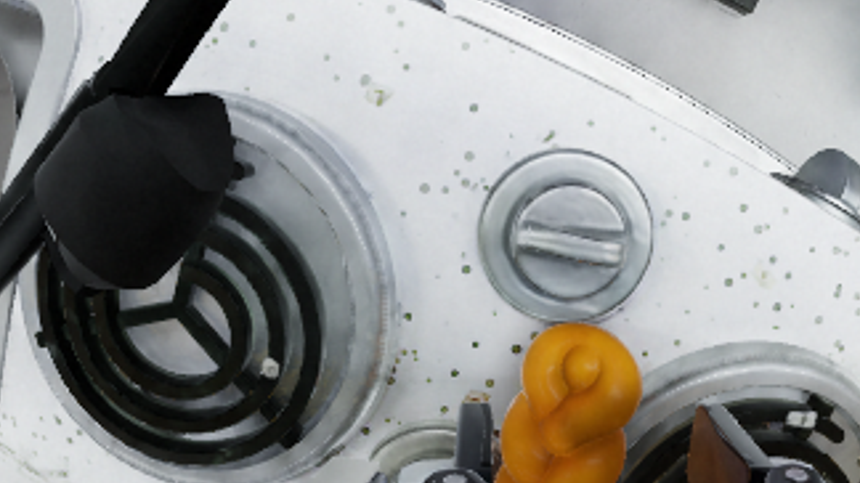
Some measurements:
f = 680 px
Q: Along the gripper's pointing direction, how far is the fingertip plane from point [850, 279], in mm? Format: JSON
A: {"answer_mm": 47}
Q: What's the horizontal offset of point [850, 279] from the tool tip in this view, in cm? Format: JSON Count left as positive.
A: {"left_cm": -9.8}
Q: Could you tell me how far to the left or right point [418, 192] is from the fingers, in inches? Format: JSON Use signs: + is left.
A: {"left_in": 1.8}
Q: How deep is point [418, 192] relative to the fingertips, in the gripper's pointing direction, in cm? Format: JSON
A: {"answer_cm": 4.8}
